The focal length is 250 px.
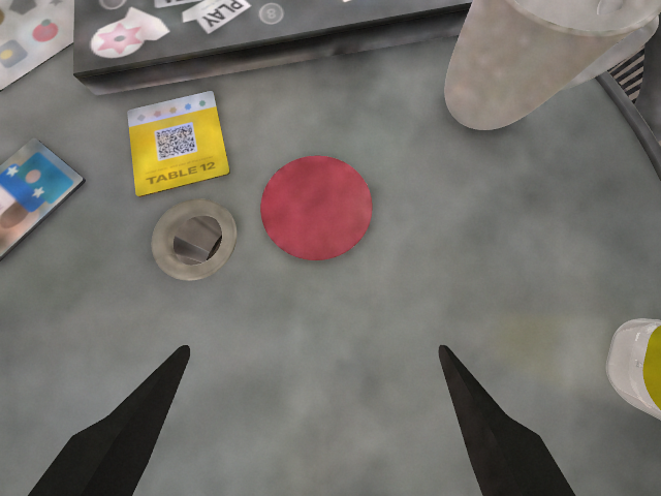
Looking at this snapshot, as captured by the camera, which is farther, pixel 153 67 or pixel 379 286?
pixel 153 67

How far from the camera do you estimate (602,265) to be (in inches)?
7.62

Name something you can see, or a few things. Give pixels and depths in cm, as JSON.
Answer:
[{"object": "yellow card", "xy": [191, 141], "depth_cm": 22.1}, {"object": "red round coaster", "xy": [338, 200], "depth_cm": 20.5}]

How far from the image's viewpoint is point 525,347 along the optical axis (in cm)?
18.0

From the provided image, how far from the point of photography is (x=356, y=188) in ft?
0.681

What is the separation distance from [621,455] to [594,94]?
0.293m

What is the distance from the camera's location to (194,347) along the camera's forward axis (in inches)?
7.19

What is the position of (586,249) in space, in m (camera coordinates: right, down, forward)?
(0.203, 0.001, 0.197)

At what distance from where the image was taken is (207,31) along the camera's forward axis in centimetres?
22.0

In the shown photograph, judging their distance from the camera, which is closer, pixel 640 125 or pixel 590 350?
pixel 590 350

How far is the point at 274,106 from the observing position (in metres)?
0.231

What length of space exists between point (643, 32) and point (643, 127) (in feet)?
0.330

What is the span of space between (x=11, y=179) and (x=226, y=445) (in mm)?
284

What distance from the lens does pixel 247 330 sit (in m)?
0.185

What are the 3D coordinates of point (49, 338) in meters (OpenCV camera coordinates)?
(-0.211, 0.068, 0.185)

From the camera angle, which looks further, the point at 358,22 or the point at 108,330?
the point at 358,22

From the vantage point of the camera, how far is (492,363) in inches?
7.01

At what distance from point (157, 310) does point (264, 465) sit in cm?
13.4
